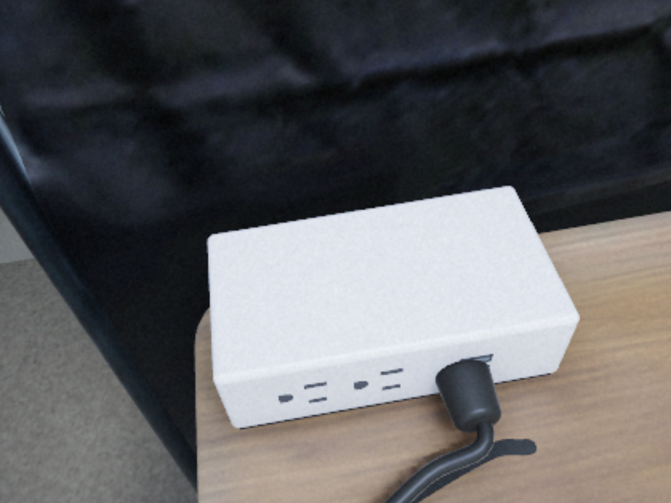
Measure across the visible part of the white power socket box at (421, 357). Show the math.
True size: about 13.6 cm
Endpoints: (217, 391), (573, 332)
Apparent size = sqrt((573 - 217)^2 + (391 - 332)^2) = 361 px
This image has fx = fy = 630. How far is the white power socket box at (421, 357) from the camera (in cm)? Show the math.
Distance = focal length * true size / apparent size = 630 * 13.6 / 361 = 23.7 cm
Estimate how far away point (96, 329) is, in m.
0.37
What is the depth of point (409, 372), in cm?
24.2
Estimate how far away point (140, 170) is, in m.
0.29
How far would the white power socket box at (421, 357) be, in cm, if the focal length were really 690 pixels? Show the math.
Distance = focal length * true size / apparent size = 690 * 13.6 / 361 = 26.0 cm
